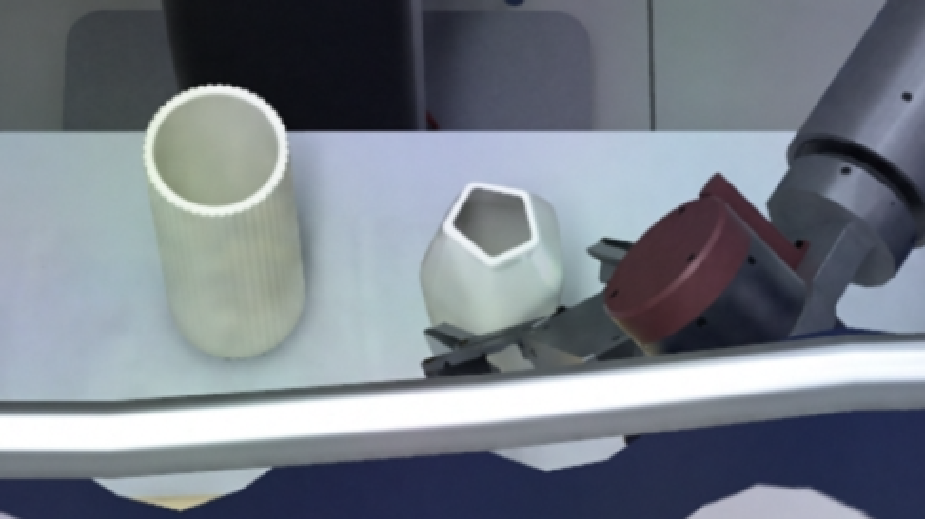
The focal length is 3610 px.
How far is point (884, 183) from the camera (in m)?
1.490
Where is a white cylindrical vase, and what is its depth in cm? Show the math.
Position in the image: (219, 261)
Edges: (156, 233), (296, 209)
Span in pixels = sqrt((296 - 156)^2 + (233 - 209)^2) = 142 px
Real span: about 7.6 cm
Depth = focal length * real span / span in pixels = 3610 * 7.6 / 142 = 193.2 cm
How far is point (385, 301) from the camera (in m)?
2.077
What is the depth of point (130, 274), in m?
2.074
